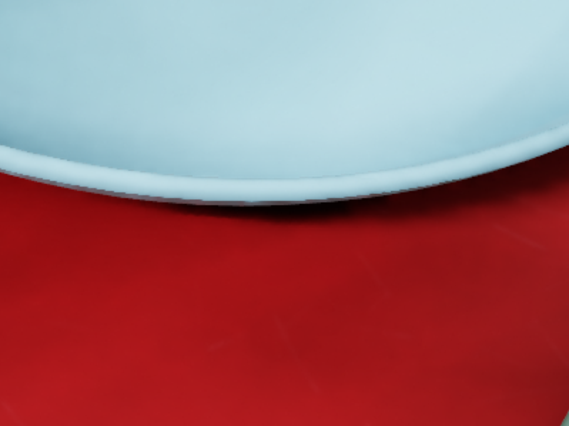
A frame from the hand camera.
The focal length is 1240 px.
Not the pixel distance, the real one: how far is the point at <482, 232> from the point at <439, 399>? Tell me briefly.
Somewhere around 22 millimetres.
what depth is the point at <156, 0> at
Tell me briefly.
Depth: 154 millimetres.
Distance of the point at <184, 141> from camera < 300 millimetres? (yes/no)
Yes
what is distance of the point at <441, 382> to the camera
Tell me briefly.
145 millimetres from the camera.
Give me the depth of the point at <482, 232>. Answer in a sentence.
It's about 152 millimetres away.
